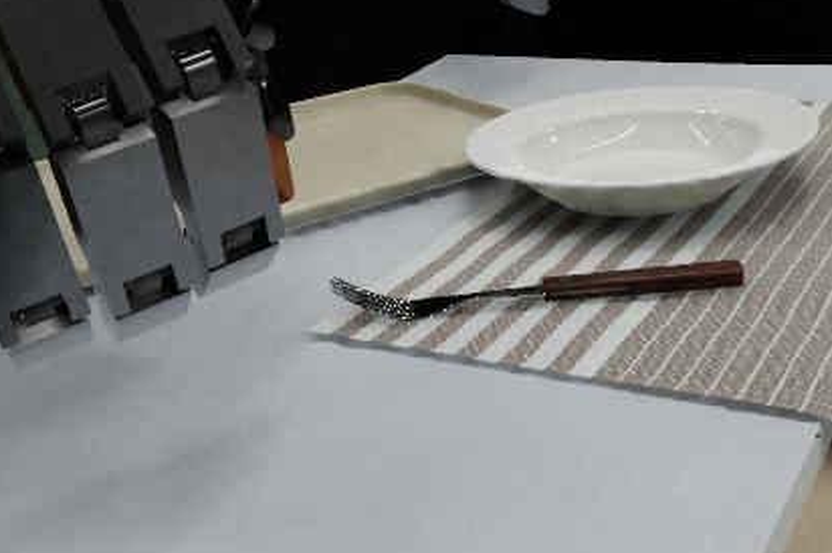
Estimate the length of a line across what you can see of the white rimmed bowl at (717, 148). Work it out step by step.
True size ≈ 19.4 cm
Edge pixels: (464, 151), (797, 151)
Size in pixels = 797 − 464 = 333 px
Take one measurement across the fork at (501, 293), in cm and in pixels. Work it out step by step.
True size ≈ 19.5 cm
Edge pixels: (345, 300), (742, 283)
Size in pixels = √((742 − 345)² + (300 − 283)²) = 397 px
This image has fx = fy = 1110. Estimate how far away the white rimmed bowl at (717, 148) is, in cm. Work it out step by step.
Depth = focal length × true size / size in pixels = 1110 × 19.4 / 333 = 64.7 cm
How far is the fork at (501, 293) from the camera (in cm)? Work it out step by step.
Depth = focal length × true size / size in pixels = 1110 × 19.5 / 397 = 54.5 cm
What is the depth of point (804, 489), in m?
0.41
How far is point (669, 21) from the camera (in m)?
2.02
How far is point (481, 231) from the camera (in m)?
0.65
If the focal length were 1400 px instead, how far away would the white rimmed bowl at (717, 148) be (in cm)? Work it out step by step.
Depth = focal length × true size / size in pixels = 1400 × 19.4 / 333 = 81.6 cm
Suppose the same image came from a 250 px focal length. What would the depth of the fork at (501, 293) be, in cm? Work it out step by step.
Depth = focal length × true size / size in pixels = 250 × 19.5 / 397 = 12.3 cm
